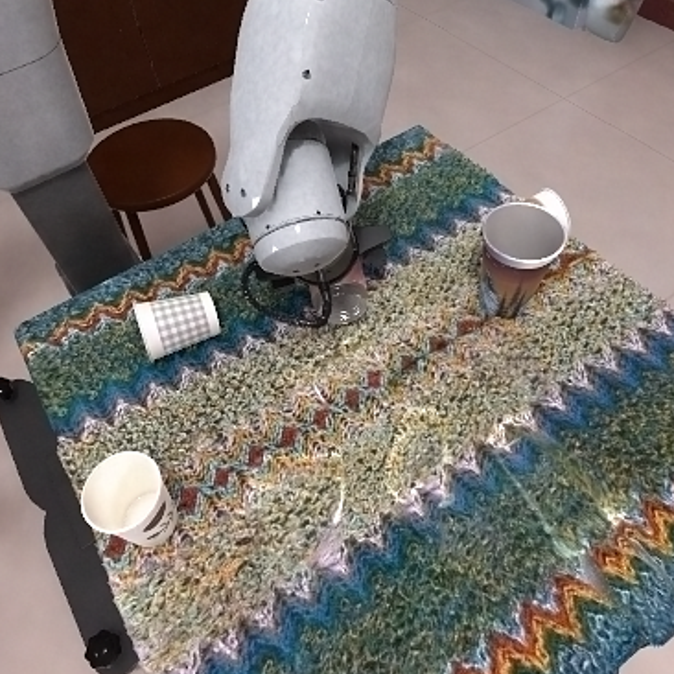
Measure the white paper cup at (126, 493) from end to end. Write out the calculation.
Actual size ≈ 9.5 cm
Edge pixels: (86, 480), (176, 511)
Size in pixels = sqrt((176 - 86)^2 + (511 - 480)^2) = 95 px
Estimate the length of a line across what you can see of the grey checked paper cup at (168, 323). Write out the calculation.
Actual size ≈ 8.6 cm
Edge pixels: (142, 332), (215, 310)
Size in pixels = sqrt((215 - 142)^2 + (332 - 310)^2) = 76 px
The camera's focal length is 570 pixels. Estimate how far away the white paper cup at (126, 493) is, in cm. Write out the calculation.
Depth = focal length * actual size / size in pixels = 570 * 9.5 / 95 = 57.0 cm
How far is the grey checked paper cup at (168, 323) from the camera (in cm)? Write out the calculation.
Depth = focal length * actual size / size in pixels = 570 * 8.6 / 76 = 64.5 cm
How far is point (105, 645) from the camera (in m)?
1.045
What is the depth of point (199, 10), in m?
2.051
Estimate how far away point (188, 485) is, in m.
0.596
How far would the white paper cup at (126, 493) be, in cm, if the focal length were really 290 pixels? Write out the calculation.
Depth = focal length * actual size / size in pixels = 290 * 9.5 / 95 = 29.0 cm
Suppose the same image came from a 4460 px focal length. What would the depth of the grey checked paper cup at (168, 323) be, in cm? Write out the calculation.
Depth = focal length * actual size / size in pixels = 4460 * 8.6 / 76 = 504.7 cm
